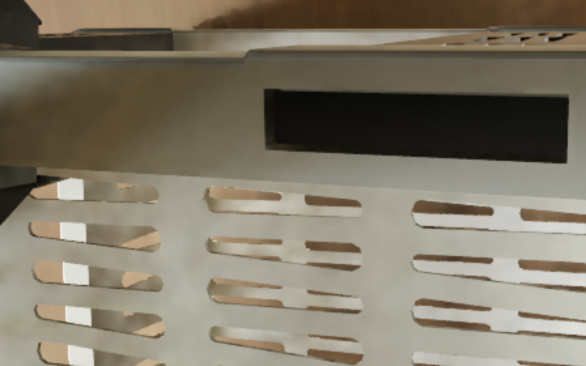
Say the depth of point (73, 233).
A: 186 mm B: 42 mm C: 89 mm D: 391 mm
D

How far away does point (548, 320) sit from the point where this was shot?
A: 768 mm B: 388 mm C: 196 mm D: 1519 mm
B

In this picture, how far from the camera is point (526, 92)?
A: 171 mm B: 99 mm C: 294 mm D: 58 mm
B

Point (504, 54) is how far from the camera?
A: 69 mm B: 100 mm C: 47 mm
B

